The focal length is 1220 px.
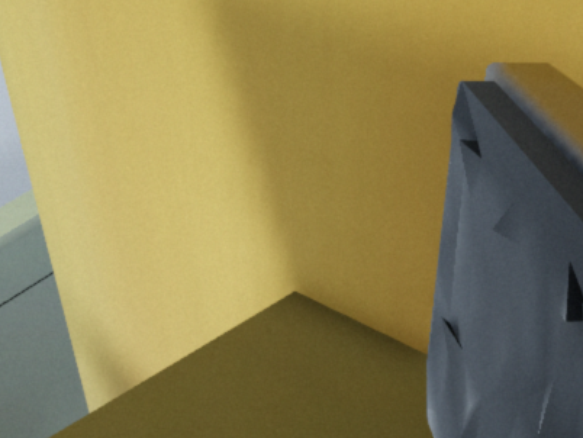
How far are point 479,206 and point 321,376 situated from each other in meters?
0.150

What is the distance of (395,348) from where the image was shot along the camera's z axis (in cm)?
21.8

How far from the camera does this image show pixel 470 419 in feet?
0.232

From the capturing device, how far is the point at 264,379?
8.61 inches

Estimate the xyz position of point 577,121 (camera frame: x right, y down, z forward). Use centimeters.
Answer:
(1.5, -0.5, 6.5)

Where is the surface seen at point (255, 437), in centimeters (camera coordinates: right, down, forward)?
(-0.6, 3.7, 20.5)

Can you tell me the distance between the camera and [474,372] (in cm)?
7.0

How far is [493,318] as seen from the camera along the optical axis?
0.217 feet

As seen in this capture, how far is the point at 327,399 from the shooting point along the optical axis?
8.27 inches

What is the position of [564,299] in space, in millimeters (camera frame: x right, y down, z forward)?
(12, 4, 54)

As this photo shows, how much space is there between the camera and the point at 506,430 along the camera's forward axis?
0.210ft

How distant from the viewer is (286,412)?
0.686ft

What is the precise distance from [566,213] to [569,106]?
1.3cm

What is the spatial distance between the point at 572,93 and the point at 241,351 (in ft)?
0.534

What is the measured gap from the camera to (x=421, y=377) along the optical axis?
210 millimetres
